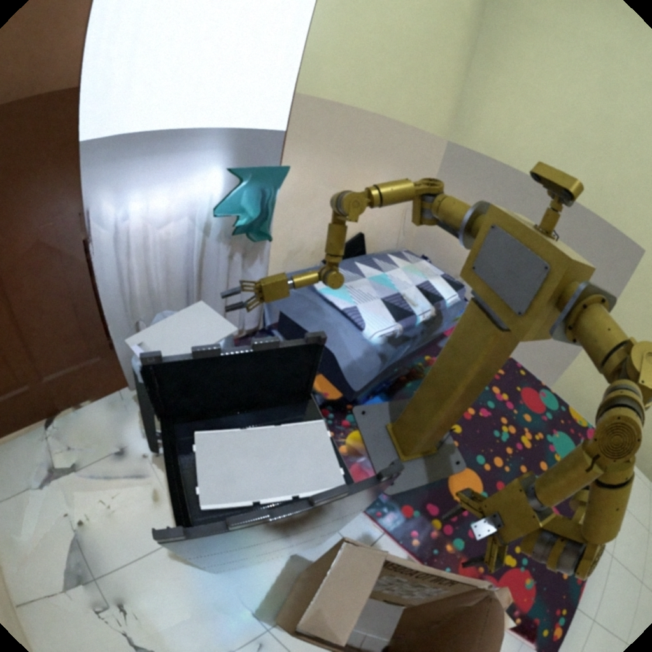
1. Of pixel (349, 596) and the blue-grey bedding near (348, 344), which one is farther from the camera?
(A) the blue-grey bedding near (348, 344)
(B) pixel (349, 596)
(A)
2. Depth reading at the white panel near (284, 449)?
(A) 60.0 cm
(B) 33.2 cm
(A)
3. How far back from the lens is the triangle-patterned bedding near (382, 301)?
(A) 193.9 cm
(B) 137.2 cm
(B)
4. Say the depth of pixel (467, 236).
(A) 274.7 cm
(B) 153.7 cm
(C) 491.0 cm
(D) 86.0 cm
(D)
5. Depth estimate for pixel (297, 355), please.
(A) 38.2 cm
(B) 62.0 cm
(B)
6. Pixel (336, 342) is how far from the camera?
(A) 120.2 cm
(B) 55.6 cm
(A)
